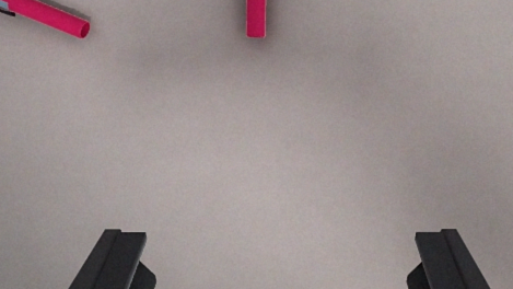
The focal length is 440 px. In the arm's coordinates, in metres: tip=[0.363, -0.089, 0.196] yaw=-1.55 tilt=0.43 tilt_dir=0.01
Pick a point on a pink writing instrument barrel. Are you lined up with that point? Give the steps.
Pink writing instrument barrel: at (254, 2)
Going straight down, the gripper lands at: (284, 157)
Offset right in the image ~ -0.016 m
Offset up in the image ~ 0.088 m
Image right, in the arm's axes = (cos(yaw), sin(yaw)) = (cos(-1.55), sin(-1.55)) = (0.021, -1.000)
Image up, in the arm's axes = (-sin(yaw), cos(yaw)) = (1.000, 0.021)
Move = offset right * image right + offset up * image up = -0.016 * (0.021, -1.000) + 0.088 * (1.000, 0.021) = (0.088, 0.018) m
Target = tip + move = (0.363, -0.089) + (0.088, 0.018) = (0.451, -0.071) m
Distance to move = sqrt(0.088**2 + 0.018**2) = 0.090 m
Lined up (within 0.02 m)? 0.090 >= 0.02, so no
